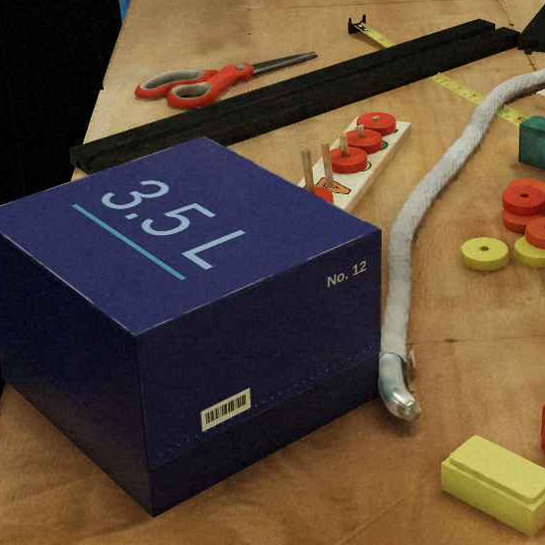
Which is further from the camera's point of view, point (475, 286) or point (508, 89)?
point (508, 89)

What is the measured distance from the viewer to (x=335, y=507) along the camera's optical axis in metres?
0.71

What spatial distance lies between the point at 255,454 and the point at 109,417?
3.63 inches

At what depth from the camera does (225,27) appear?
143.7 centimetres

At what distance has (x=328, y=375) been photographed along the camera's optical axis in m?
0.76

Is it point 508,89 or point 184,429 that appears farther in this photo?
point 508,89

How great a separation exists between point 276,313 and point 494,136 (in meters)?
0.50

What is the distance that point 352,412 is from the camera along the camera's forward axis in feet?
2.59

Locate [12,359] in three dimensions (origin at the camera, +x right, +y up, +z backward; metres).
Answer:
(-0.167, -0.056, -0.821)

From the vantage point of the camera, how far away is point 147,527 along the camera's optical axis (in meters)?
0.71

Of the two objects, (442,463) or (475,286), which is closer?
(442,463)

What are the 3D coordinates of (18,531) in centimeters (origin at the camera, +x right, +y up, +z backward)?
(-14.2, -14.5, -71.7)

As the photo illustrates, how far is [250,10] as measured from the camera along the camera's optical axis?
1486 mm

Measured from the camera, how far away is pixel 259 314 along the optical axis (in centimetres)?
70.6

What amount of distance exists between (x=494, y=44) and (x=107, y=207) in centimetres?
66.3

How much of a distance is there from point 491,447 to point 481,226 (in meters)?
0.31

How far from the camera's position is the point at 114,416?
2.339 ft
